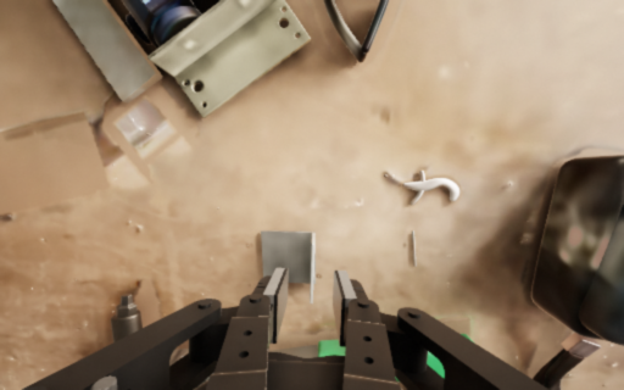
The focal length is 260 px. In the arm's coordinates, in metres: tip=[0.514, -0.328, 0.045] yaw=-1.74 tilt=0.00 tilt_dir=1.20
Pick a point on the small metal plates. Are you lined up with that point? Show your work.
Small metal plates: pixel (280, 243)
Where the gripper would land: (311, 276)
Offset right in the picture: about -0.024 m
Offset up in the picture: about 0.013 m
Picture right, in the arm's axes = (cos(yaw), sin(yaw)) = (cos(-1.74), sin(-1.74)) = (-0.168, -0.986)
Picture up, in the arm's axes = (-sin(yaw), cos(yaw)) = (0.986, -0.168)
Move = offset right * picture right + offset up * picture up = -0.024 * (-0.168, -0.986) + 0.013 * (0.986, -0.168) = (0.017, 0.021) m
New position = tip + move = (0.514, -0.328) + (0.017, 0.021) = (0.531, -0.307) m
Distance to move = sqrt(0.017^2 + 0.021^2) = 0.027 m
Lined up (within 0.02 m)? 0.027 >= 0.02, so no
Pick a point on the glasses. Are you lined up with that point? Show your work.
Glasses: pixel (360, 50)
Where the gripper would land: (311, 276)
Offset right in the picture: about 0.023 m
Offset up in the picture: about 0.138 m
Picture right, in the arm's axes = (cos(yaw), sin(yaw)) = (cos(-1.74), sin(-1.74)) = (-0.168, -0.986)
Picture up, in the arm's axes = (-sin(yaw), cos(yaw)) = (0.986, -0.168)
Move = offset right * picture right + offset up * picture up = 0.023 * (-0.168, -0.986) + 0.138 * (0.986, -0.168) = (0.132, -0.046) m
New position = tip + move = (0.514, -0.328) + (0.132, -0.046) = (0.646, -0.374) m
Distance to move = sqrt(0.132^2 + (-0.046)^2) = 0.140 m
Lined up (within 0.02 m)? 0.140 >= 0.02, so no
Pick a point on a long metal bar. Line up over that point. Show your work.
Long metal bar: pixel (115, 63)
Where the gripper would land: (311, 276)
Offset right in the picture: about -0.143 m
Offset up in the picture: about 0.137 m
Picture right, in the arm's axes = (cos(yaw), sin(yaw)) = (cos(-1.74), sin(-1.74)) = (-0.168, -0.986)
Picture up, in the arm's axes = (-sin(yaw), cos(yaw)) = (0.986, -0.168)
Move = offset right * picture right + offset up * picture up = -0.143 * (-0.168, -0.986) + 0.137 * (0.986, -0.168) = (0.159, 0.118) m
New position = tip + move = (0.514, -0.328) + (0.159, 0.118) = (0.673, -0.210) m
Distance to move = sqrt(0.159^2 + 0.118^2) = 0.198 m
Already lined up (within 0.02 m)? 0.198 >= 0.02, so no
